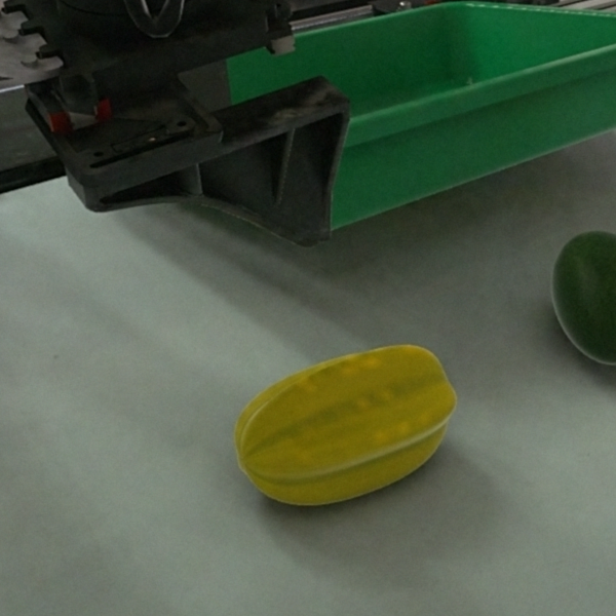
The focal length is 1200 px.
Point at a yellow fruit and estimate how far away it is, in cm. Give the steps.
Pixel: (364, 447)
Edge pixels: (239, 465), (452, 389)
Span in the image = sqrt((452 - 239)^2 + (465 - 389)^2) = 226 px
True span ≈ 10.1 cm
Distance = focal length * true span / span in the image = 1200 * 10.1 / 226 = 53.6 cm
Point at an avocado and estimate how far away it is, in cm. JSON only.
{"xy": [611, 291], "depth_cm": 61.5}
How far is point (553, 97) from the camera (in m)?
0.746
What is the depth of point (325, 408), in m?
0.509
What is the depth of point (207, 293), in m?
0.674
